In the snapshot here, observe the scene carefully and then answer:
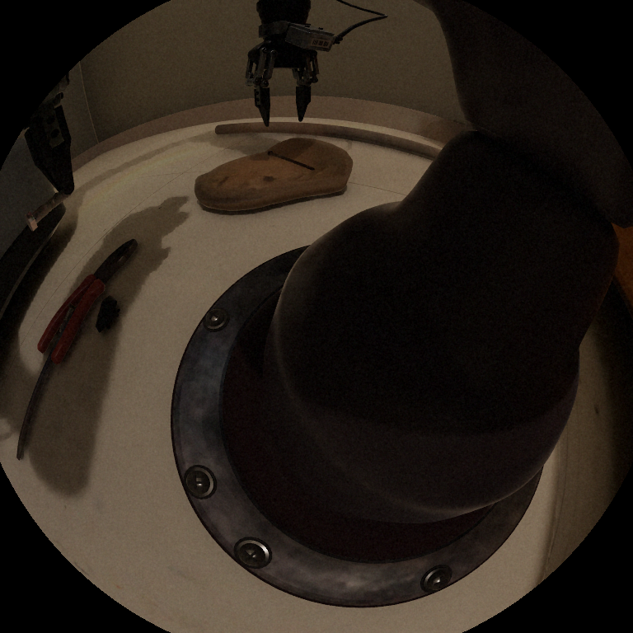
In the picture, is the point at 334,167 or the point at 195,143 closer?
the point at 334,167

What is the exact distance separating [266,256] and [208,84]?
3.938 ft

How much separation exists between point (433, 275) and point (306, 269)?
1.12 inches

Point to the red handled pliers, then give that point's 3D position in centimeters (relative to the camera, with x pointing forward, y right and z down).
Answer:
[117,260], at (20.0, -22.4, -6.3)

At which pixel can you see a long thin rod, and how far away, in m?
[49, 362], 0.128 m

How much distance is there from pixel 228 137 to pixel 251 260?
2.032ft

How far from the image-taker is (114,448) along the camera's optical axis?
4.18 inches

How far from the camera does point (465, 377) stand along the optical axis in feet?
0.09

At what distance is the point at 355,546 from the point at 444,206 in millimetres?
95

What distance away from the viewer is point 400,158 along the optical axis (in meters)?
0.42

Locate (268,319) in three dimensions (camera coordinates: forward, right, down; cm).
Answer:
(10.2, -2.1, 0.1)

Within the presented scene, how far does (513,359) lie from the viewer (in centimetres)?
2.4

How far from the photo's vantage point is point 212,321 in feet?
0.35

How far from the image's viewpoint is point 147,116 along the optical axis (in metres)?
0.80

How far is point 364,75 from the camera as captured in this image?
547 mm

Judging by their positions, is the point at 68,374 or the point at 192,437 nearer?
the point at 192,437

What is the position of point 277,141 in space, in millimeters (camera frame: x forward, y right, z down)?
(473, -96, -428)

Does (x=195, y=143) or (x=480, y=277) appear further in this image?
(x=195, y=143)

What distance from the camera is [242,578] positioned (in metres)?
0.07
